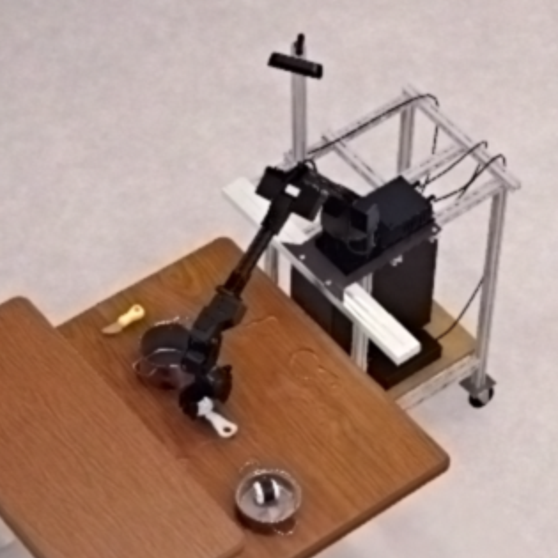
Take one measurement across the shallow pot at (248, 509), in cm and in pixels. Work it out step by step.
True size ≈ 10.1 cm
Edges: (236, 492), (299, 503)
Size in pixels = √((299 − 236)² + (503 − 492)²) = 64 px
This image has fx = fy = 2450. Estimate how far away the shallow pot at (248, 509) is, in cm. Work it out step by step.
Distance = focal length × true size ÷ size in pixels = 2450 × 10.1 ÷ 64 = 386.6 cm
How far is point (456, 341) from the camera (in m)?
4.685
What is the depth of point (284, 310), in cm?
410.9
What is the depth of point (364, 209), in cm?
405.8
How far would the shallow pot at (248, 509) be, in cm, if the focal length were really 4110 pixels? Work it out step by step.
Distance = focal length × true size ÷ size in pixels = 4110 × 10.1 ÷ 64 = 648.6 cm
